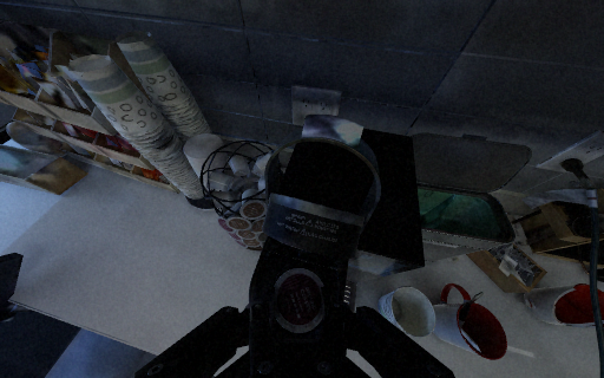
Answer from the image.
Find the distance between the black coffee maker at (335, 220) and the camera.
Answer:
0.150 meters
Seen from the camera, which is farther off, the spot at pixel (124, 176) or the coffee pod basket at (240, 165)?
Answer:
the spot at pixel (124, 176)
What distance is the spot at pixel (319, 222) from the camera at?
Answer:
0.149 meters
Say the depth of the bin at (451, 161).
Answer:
0.366 meters
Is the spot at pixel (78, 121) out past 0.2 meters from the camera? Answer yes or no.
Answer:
yes
